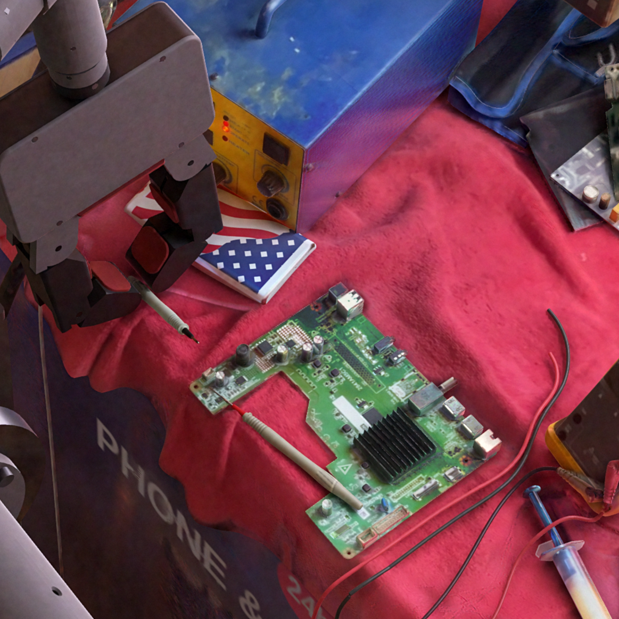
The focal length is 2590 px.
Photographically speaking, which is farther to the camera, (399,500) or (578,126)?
(578,126)

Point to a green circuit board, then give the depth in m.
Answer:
(344, 358), 2.052 m

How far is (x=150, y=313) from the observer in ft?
6.776

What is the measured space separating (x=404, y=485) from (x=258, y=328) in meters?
0.179

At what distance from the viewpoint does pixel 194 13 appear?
206.5 centimetres

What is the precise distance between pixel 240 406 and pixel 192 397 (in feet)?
0.131

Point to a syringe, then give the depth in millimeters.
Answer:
(577,574), 1938 millimeters

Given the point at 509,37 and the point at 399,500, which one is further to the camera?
the point at 509,37

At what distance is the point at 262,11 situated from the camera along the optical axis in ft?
6.693

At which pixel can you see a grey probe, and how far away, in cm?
(171,318), 201.2 cm

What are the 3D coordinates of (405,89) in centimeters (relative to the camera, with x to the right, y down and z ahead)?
(7.9, -18.0, 211.7)

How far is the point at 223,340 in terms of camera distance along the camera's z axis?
2047 millimetres

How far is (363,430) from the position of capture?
6.617ft

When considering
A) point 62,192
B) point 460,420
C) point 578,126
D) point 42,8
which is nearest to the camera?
point 42,8

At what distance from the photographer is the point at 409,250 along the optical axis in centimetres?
210.8

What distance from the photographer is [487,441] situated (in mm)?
2005

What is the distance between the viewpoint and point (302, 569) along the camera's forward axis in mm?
2016

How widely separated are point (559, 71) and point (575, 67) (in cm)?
1.4

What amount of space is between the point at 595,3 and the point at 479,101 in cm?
12.8

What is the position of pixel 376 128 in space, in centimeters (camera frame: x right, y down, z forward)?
(5.5, -14.8, 211.2)
